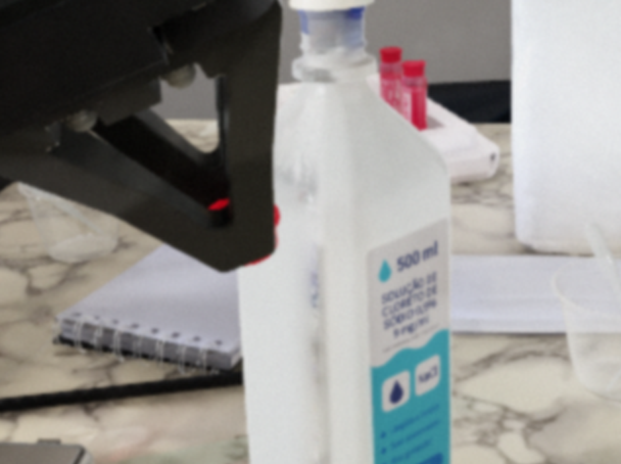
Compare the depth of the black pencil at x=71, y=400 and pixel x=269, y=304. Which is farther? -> It would be the black pencil at x=71, y=400.
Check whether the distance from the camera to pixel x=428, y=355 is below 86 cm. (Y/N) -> Y
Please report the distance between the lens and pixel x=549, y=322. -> 57.3 cm from the camera.
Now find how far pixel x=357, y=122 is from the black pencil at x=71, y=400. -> About 25.7 cm apart.
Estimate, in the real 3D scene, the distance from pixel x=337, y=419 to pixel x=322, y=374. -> They're about 1.7 cm apart.
